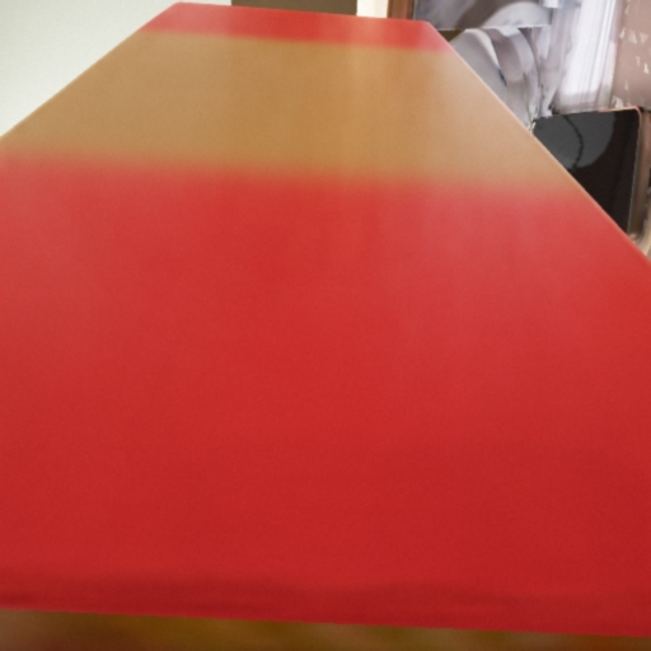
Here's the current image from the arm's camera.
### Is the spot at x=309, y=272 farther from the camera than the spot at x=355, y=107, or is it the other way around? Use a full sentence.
Comparing how far the spot at x=309, y=272 and the spot at x=355, y=107 are from the camera, the farther is the spot at x=355, y=107.

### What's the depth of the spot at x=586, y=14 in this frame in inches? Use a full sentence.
Looking through the camera, the spot at x=586, y=14 is about 20.0 in away.

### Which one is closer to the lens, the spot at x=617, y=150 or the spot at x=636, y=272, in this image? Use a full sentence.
Between the spot at x=617, y=150 and the spot at x=636, y=272, the one that comes first in depth is the spot at x=636, y=272.

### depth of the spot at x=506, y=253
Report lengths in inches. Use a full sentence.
The spot at x=506, y=253 appears at a camera distance of 2.5 in.

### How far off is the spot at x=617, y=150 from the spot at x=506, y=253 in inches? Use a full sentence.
Between the spot at x=506, y=253 and the spot at x=617, y=150, the distance is 17.2 in.

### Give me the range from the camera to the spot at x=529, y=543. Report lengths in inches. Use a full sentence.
The distance between the lens and the spot at x=529, y=543 is 1.3 in.

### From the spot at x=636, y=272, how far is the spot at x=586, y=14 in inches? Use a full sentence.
The Euclidean distance from the spot at x=636, y=272 to the spot at x=586, y=14 measures 20.3 in.

